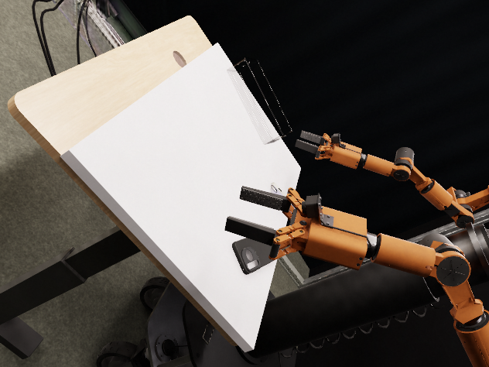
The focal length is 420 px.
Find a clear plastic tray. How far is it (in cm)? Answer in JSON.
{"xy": [265, 111], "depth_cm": 127.3}
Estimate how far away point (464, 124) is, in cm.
226.2
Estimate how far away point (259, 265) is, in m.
0.968
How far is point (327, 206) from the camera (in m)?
2.653
